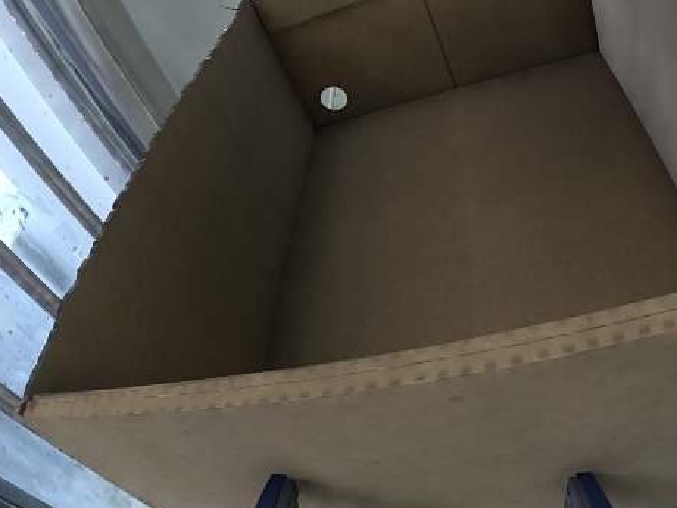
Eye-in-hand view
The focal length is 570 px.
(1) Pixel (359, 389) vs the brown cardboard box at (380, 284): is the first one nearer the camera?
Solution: yep
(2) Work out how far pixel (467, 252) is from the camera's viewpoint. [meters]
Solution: The picture puts pixel (467, 252) at a depth of 0.248 metres.
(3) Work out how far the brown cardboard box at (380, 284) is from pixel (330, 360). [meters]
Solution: Measured in 3D, the distance from the brown cardboard box at (380, 284) to pixel (330, 360) is 0.042 metres.
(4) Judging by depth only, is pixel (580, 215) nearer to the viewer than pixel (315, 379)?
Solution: nope
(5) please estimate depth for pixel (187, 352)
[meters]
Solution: The distance between the lens and pixel (187, 352) is 0.204 metres.
